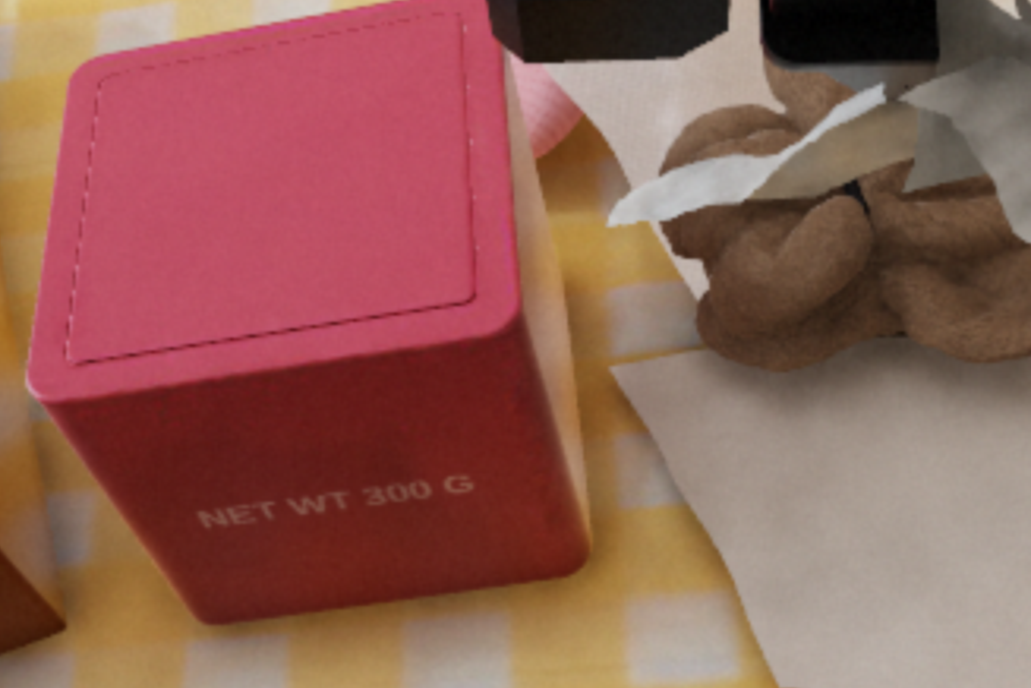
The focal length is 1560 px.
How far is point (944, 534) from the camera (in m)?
0.410
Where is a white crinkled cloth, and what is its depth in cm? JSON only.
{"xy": [1019, 77], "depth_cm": 26.2}
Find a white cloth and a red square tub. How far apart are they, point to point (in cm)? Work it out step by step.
White cloth: pixel (884, 528), depth ≈ 41.5 cm
Red square tub: pixel (241, 538), depth ≈ 40.6 cm
Gap across the image ≈ 17.0 cm
Depth gap = 41.5 − 40.6 = 0.9 cm
Distance = √(gap across the image² + depth gap²) = √(17.0² + 0.9²) = 17.0 cm
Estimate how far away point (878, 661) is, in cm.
39.6
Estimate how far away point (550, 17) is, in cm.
24.7
